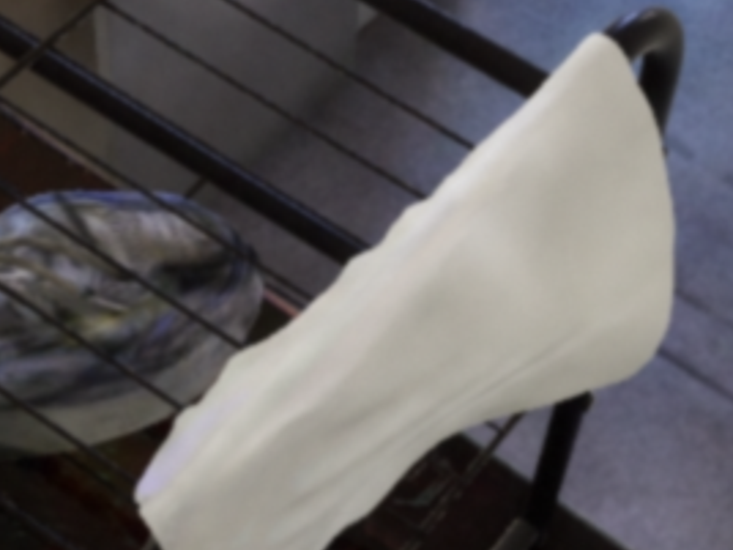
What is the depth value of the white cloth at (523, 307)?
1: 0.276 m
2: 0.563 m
2

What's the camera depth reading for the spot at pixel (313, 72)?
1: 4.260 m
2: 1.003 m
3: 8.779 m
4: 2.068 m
4

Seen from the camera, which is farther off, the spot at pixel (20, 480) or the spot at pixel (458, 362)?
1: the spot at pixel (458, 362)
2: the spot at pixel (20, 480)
2

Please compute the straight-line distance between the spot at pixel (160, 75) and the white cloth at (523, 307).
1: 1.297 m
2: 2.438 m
1

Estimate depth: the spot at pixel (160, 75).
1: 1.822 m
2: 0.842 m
1

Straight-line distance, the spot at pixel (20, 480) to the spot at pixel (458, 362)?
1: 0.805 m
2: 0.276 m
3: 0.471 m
3

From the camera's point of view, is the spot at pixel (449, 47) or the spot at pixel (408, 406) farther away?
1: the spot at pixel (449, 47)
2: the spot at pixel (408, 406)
1

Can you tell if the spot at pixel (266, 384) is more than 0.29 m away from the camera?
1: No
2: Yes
2

